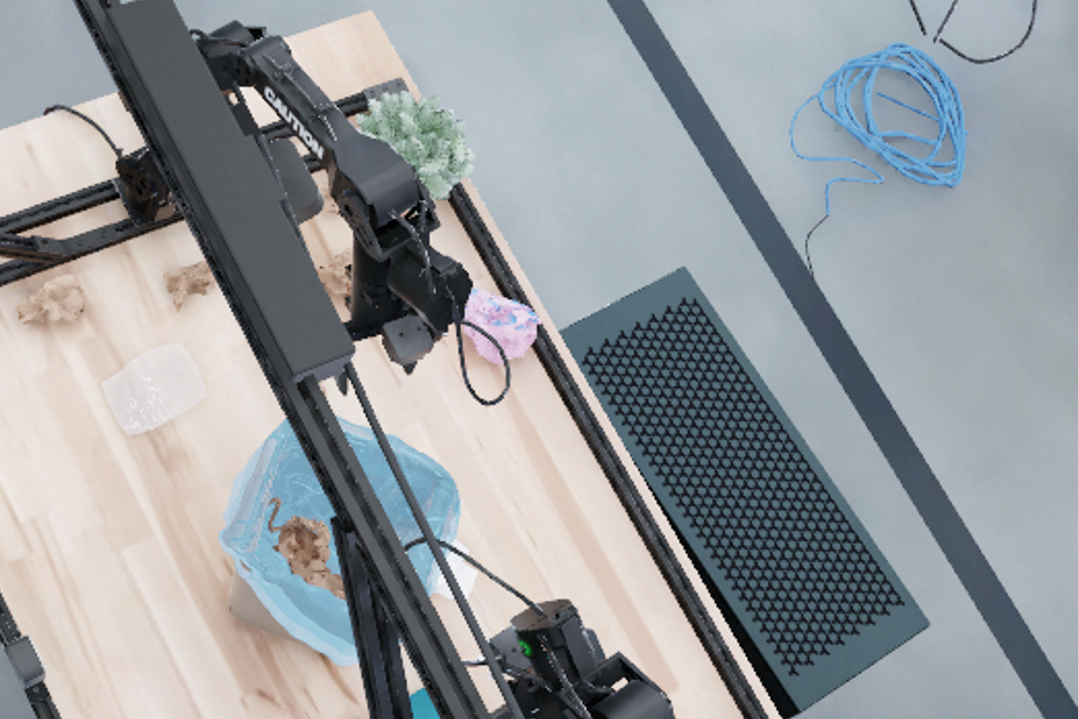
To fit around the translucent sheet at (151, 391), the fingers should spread 0.12m.
